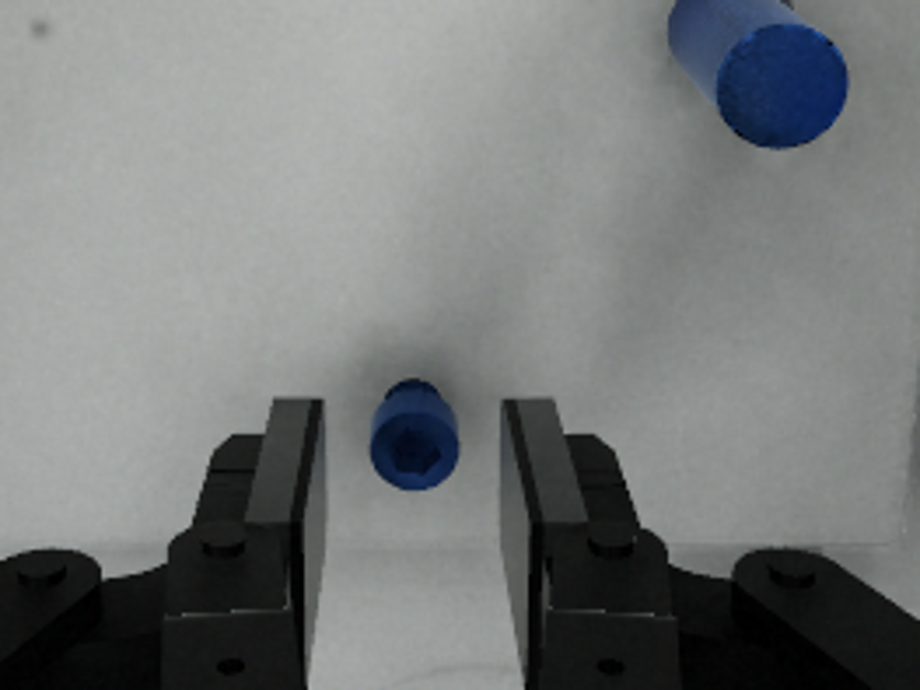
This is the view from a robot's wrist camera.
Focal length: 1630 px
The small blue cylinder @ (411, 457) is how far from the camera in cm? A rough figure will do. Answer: approximately 24 centimetres
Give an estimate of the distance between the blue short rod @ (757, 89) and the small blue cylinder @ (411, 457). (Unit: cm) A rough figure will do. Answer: approximately 8 centimetres
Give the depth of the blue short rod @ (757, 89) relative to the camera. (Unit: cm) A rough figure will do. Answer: approximately 19 centimetres
